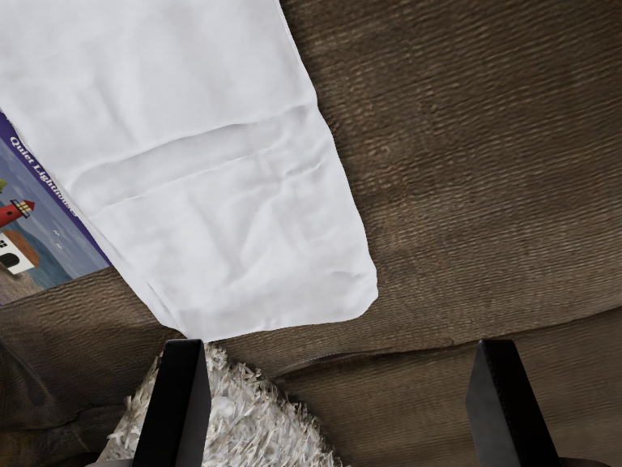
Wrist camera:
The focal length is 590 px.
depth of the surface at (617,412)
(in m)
approx. 0.502 meters

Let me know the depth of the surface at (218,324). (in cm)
approx. 44.8 centimeters

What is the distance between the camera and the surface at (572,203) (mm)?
approx. 376 millimeters

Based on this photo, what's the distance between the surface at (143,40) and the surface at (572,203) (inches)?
approx. 10.9 inches

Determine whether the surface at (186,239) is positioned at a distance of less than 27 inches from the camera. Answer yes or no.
yes

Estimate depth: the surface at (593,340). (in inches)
approx. 18.7 inches

